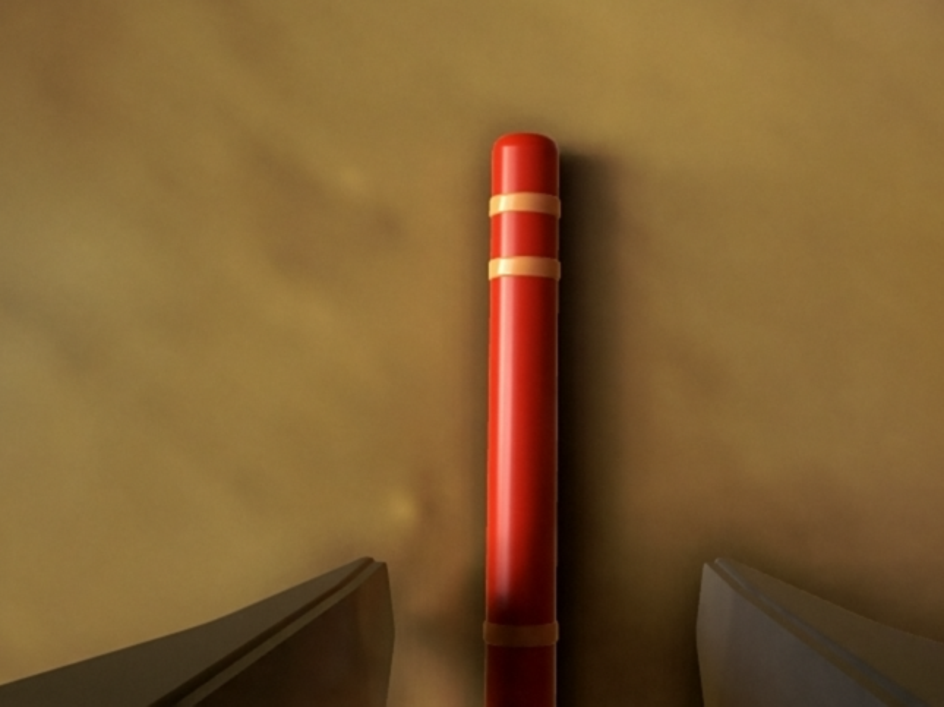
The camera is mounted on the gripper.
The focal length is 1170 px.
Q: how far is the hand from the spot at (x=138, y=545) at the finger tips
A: about 44 millimeters
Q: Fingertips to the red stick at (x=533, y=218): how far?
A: about 38 millimeters
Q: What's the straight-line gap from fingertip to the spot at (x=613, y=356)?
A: about 27 millimeters
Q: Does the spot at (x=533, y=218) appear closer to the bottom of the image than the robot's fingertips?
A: no
